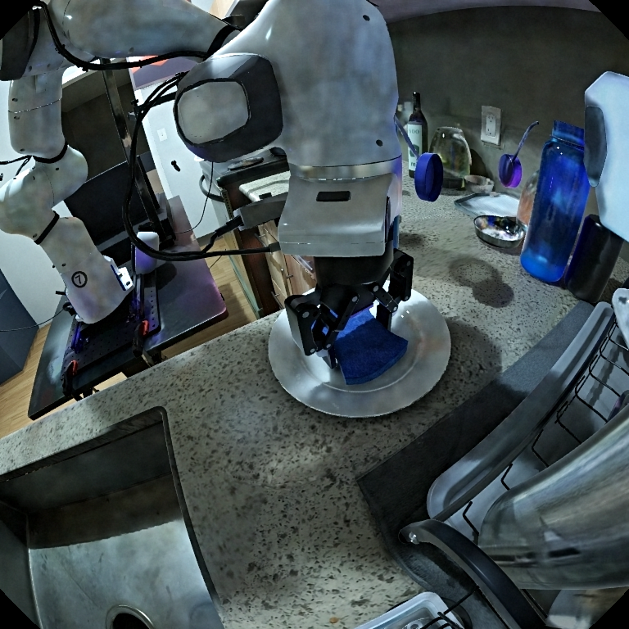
Judging from the image, how far is the black flask near x=585, y=262 from the blue water bottle near x=543, y=243 (inches)?
Answer:
approximately 3.2 inches
How far from the camera would you say the blue water bottle near x=543, y=243 is (inches)?
Answer:
approximately 13.8 inches
Which would the camera see as farther away: the black flask near x=585, y=262 or pixel x=404, y=538?
Answer:
the black flask near x=585, y=262
dist pixel x=207, y=347 to pixel x=305, y=357 (inches)?
Answer:
approximately 5.8 inches
If I'm looking through this camera, how far away is pixel x=52, y=139 (inches)?
Answer:
approximately 11.6 inches
